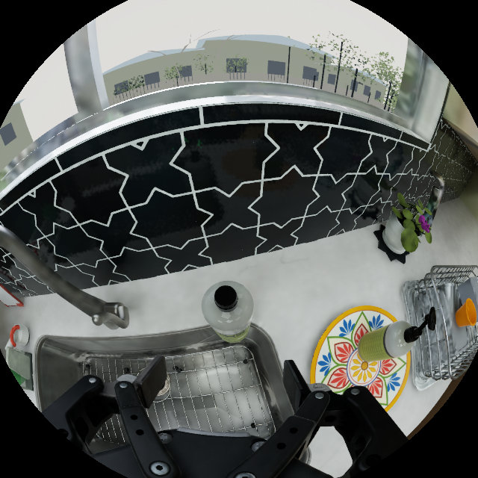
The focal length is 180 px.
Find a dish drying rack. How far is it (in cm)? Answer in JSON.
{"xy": [410, 302], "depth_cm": 32.0}
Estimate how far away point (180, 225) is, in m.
0.30
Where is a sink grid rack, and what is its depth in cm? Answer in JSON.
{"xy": [248, 349], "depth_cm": 49.1}
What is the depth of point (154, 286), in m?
0.38
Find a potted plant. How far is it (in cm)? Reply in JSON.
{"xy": [408, 230], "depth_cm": 32.0}
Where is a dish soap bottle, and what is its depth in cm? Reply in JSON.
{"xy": [220, 320], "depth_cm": 17.9}
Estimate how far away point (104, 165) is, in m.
0.18
